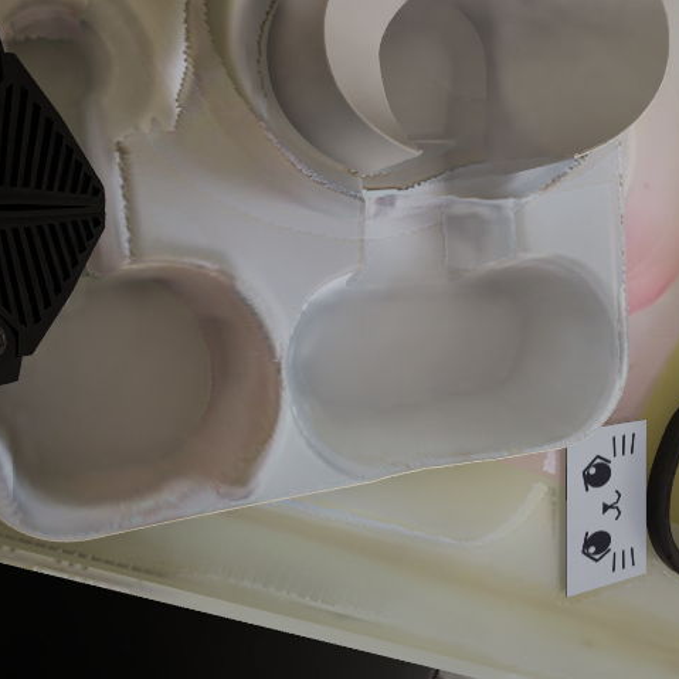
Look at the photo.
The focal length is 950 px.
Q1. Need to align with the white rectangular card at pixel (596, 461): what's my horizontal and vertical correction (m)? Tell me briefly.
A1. 0.146 m right and 0.107 m down should do it.

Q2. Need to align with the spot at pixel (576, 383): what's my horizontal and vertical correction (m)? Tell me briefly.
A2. 0.132 m right and 0.066 m down should do it.

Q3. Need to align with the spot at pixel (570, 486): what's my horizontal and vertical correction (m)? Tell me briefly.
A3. 0.134 m right and 0.117 m down should do it.

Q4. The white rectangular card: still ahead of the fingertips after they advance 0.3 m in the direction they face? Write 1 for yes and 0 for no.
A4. 0

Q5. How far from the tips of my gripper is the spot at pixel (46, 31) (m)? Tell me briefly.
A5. 0.108 m, roughly.

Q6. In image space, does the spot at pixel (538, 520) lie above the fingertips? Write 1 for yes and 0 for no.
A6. 0.

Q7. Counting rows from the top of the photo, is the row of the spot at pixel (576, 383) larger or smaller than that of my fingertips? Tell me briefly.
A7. The row number is larger for the spot at pixel (576, 383).

